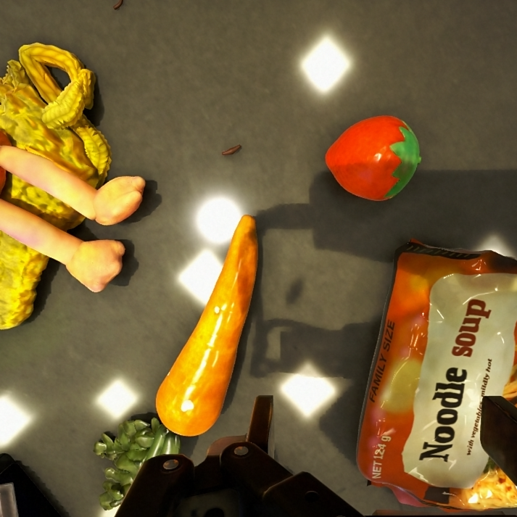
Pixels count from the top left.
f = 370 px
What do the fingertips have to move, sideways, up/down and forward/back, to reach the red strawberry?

1.1 cm to the right, 11.7 cm up and 4.2 cm forward to reach the red strawberry.

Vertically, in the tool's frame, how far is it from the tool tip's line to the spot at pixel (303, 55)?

Roughly 17.8 cm up.

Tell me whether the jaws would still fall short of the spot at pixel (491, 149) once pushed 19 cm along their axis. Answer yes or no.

No

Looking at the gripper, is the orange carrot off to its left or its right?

Left, judging by the image.

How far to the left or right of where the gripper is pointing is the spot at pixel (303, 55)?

I'd say 2.7 cm to the left.

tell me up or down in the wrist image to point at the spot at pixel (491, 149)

Nudge it up.

